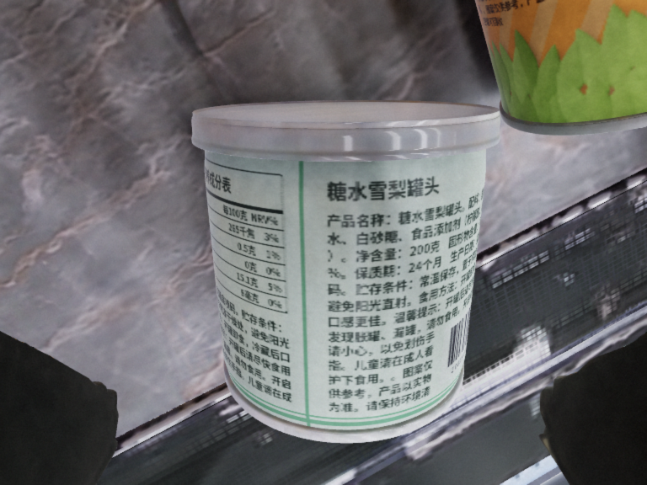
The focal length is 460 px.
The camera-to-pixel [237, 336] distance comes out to 10.3cm.
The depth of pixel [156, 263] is 14.2cm.
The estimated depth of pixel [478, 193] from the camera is 9.5cm.
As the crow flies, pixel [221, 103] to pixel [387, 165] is 7.1cm.
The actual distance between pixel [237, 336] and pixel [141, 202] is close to 5.7cm.
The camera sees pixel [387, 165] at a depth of 8.0cm.
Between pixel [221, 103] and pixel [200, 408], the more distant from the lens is pixel [200, 408].
